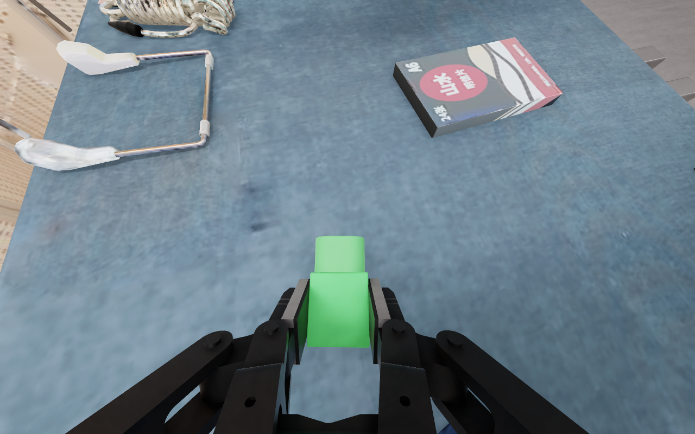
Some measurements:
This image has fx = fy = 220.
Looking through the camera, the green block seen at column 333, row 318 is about 11.1 cm away.
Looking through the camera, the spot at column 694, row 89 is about 30.1 cm away.
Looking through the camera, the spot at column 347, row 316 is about 11.1 cm away.
